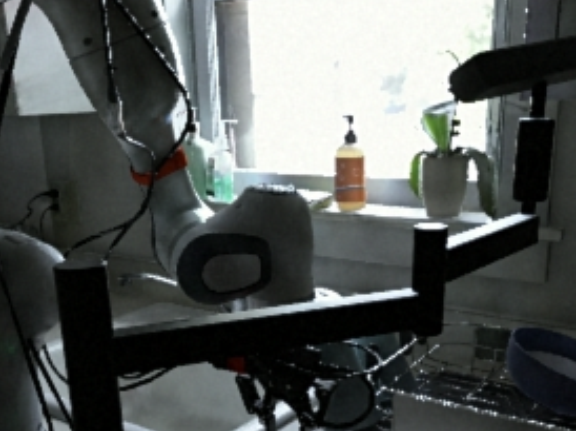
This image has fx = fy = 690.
* **nearest to cam (the blue bowl at [564, 400]|pixel [66, 74]):** the blue bowl at [564, 400]
* **estimated 3D distance, pixel [192, 358] to the blue bowl at [564, 400]:** 0.63m
* **the soap bottle at [356, 160] depth from viewpoint:** 1.37m
* **pixel [175, 379] z-depth:** 1.47m
* **pixel [373, 209] to the soap bottle at [356, 160] straight line:** 0.11m
